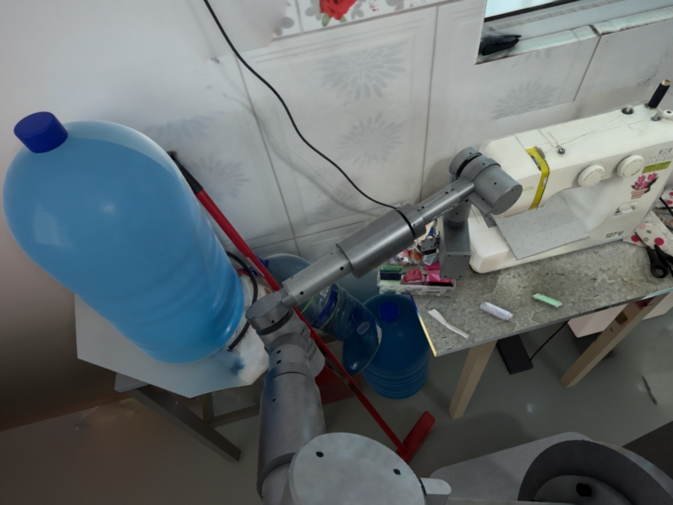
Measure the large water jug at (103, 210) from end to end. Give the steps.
True span ≈ 48.0 cm
Opposite edges: (18, 139), (239, 322)
Apparent span = √((239 - 18)² + (322 - 139)²) = 287 px
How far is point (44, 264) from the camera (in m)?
0.592
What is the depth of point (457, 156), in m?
0.612
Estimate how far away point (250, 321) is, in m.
0.551
